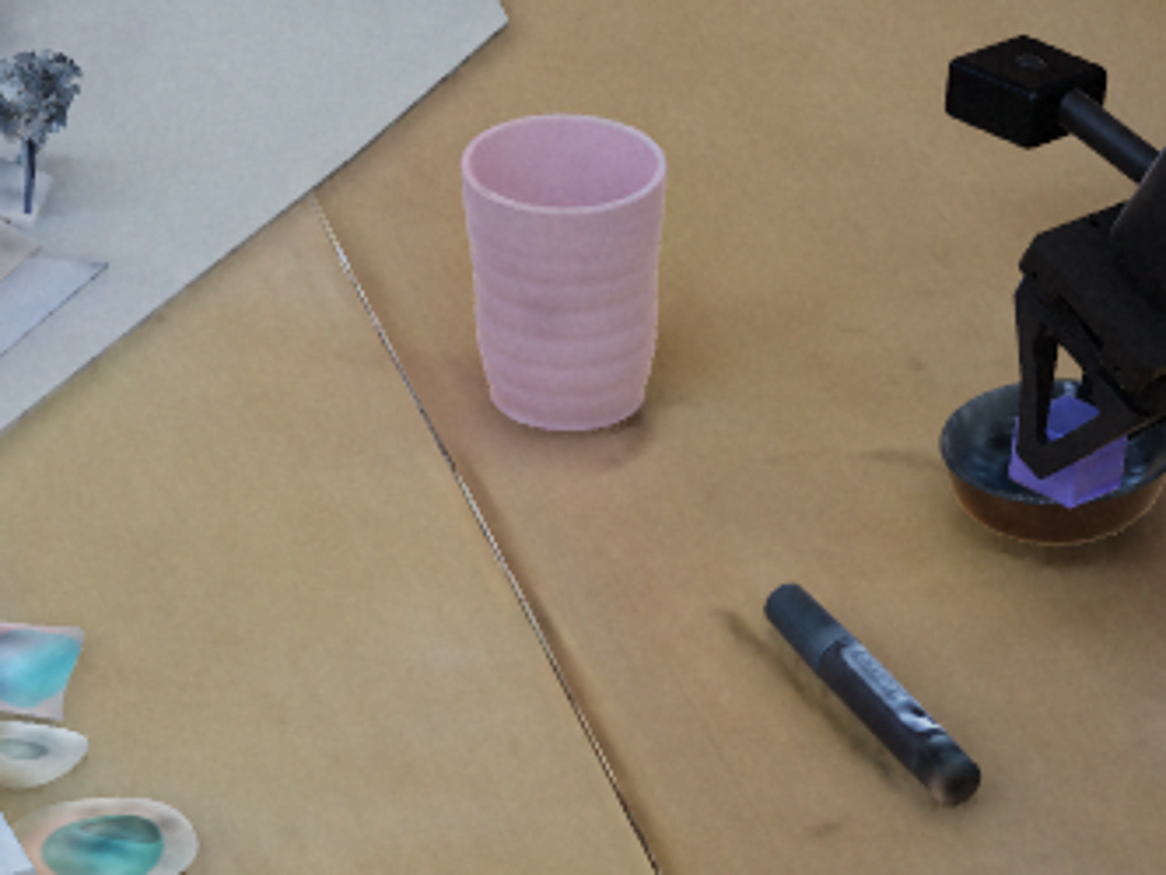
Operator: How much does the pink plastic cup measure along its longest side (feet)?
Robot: 0.4
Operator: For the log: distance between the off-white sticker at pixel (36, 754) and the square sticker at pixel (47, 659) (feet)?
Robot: 0.2
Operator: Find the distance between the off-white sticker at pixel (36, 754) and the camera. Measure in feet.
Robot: 6.9
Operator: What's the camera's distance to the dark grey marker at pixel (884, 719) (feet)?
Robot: 6.9
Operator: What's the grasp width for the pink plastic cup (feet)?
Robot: 0.2
